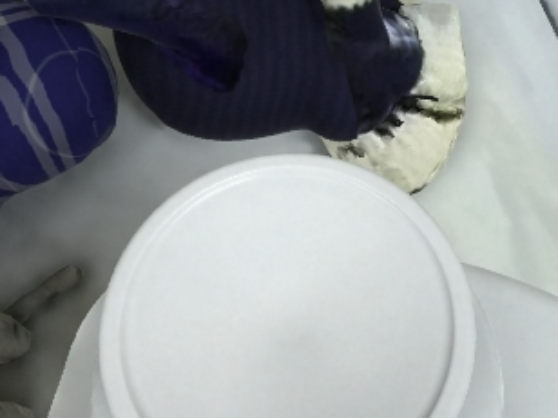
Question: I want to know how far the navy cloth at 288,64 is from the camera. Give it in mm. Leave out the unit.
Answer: 367

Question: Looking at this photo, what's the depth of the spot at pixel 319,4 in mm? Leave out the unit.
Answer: 353

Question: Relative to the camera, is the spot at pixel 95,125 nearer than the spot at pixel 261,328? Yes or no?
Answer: no

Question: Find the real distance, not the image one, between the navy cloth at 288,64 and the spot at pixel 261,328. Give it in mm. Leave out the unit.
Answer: 283

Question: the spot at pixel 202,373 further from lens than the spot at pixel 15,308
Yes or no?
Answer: no

